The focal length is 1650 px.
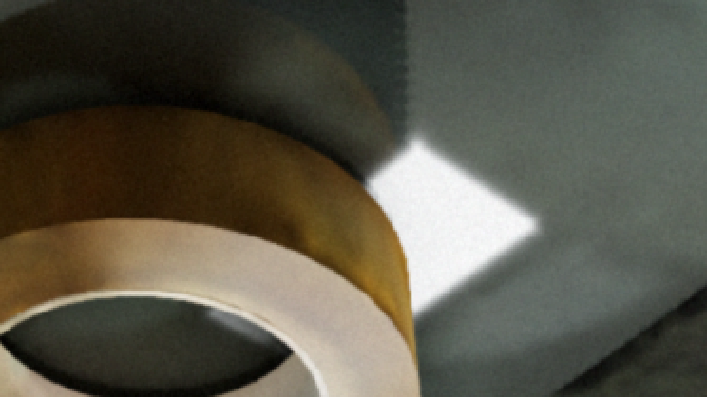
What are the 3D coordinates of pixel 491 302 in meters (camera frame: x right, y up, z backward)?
(0.014, -0.010, -0.165)

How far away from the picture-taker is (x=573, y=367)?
0.567 ft

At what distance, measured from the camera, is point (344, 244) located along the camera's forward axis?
14.2 centimetres

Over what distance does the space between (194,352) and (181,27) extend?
0.140ft

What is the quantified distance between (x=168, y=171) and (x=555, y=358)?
0.176ft

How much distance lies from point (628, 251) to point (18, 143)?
0.06m

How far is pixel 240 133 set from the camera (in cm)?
14.3

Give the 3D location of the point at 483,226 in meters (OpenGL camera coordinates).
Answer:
(0.012, -0.003, -0.157)

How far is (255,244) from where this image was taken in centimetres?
13.5

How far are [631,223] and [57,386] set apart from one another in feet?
0.20

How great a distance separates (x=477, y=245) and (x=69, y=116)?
0.138 feet

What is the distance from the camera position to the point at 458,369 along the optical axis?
172 mm

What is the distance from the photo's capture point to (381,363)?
5.79 inches

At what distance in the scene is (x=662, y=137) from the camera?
150mm

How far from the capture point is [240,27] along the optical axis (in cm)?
13.9

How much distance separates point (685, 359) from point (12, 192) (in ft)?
0.24

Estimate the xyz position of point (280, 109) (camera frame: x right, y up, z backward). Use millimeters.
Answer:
(-6, 8, -145)

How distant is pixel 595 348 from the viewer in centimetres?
17.1
